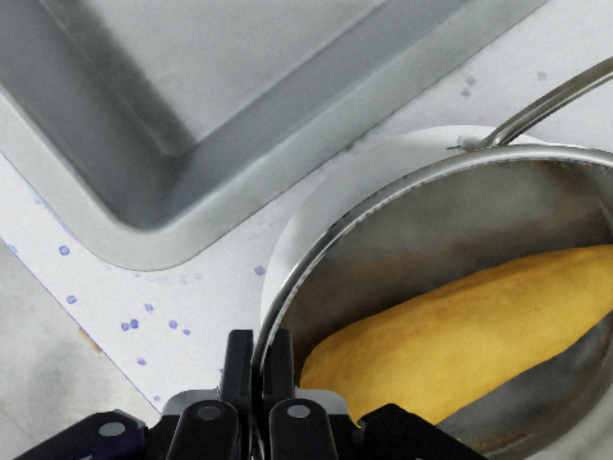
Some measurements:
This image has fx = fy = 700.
How far off is the spot at pixel (78,72) from the carrot plush toy near (493,321)?
(a) 1678 mm
(b) 789 mm
(c) 175 mm
(d) 371 mm
c
Between the spot at pixel (78,72) and the carrot plush toy near (493,321), what's closest to the camera?
(a) the spot at pixel (78,72)
(b) the carrot plush toy near (493,321)
b
The spot at pixel (494,169): less than 100 mm from camera?
(a) Yes
(b) No
b
Let me know the depth of the spot at pixel (471,31).
(a) 97 mm
(b) 458 mm
(c) 211 mm
(d) 994 mm
c
depth from camera for the spot at pixel (9,252)
(a) 418 mm
(b) 3245 mm
(c) 1639 mm
(d) 827 mm
d
